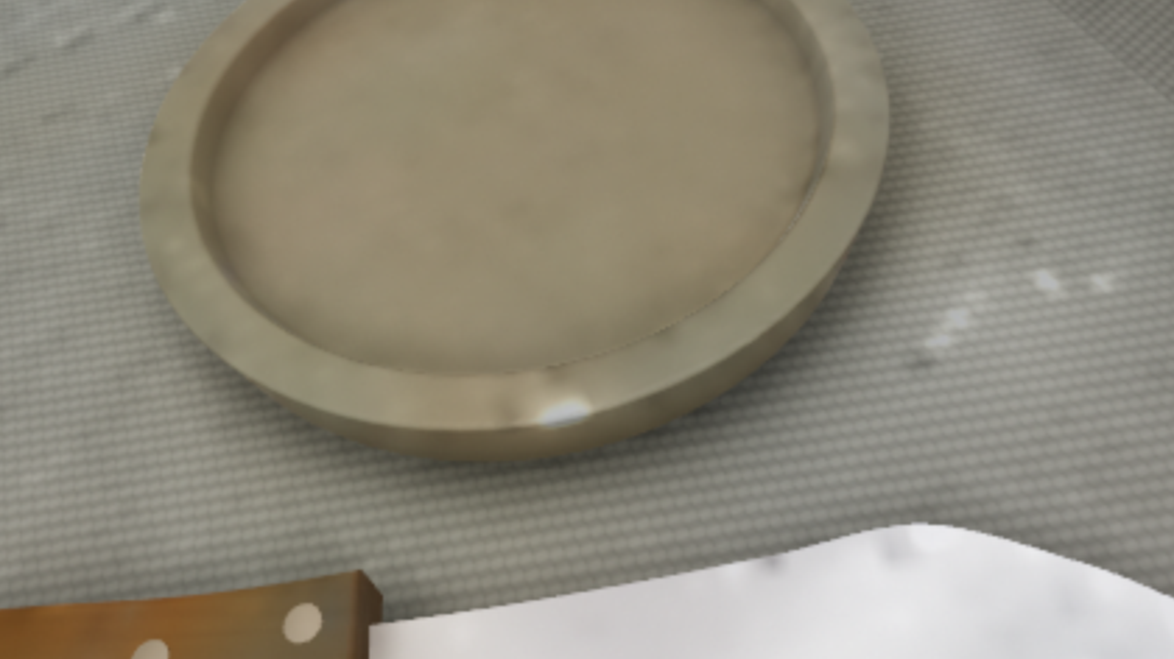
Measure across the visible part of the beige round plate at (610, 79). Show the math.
True span: about 12.3 cm
Edges: (140, 174), (883, 174)
Span in pixels = 883 - 140 = 743 px
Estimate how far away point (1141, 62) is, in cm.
17.7
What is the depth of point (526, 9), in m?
0.190
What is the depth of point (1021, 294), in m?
0.151
